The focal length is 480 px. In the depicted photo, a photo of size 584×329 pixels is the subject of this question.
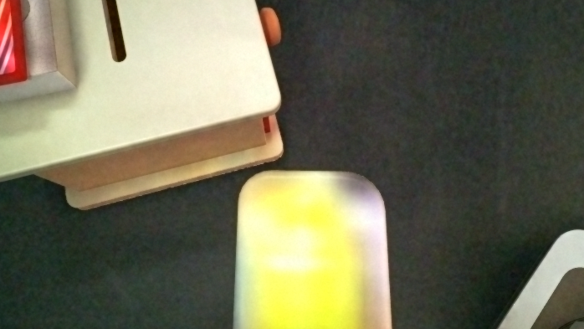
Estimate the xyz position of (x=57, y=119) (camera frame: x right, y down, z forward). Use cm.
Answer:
(-11.5, -2.2, 24.1)

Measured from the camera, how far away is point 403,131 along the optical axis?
0.353 metres

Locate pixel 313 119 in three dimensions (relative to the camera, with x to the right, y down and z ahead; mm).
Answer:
(16, -34, 356)

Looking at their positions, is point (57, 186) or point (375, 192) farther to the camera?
point (57, 186)

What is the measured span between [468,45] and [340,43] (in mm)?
100

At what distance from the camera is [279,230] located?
11.8cm

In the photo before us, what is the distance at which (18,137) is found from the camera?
239 millimetres

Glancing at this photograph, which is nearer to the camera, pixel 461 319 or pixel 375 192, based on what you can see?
pixel 375 192

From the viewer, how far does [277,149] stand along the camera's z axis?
0.338m

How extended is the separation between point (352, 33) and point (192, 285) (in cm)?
22.1

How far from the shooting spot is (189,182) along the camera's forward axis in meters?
0.346

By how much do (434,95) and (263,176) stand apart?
270 millimetres

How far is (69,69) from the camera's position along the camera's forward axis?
0.238 m

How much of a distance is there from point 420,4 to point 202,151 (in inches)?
8.29

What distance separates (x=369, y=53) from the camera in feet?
1.205

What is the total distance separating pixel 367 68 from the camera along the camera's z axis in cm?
36.5

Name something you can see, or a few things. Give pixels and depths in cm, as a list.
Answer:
- rice block (41, 73): 22.3 cm
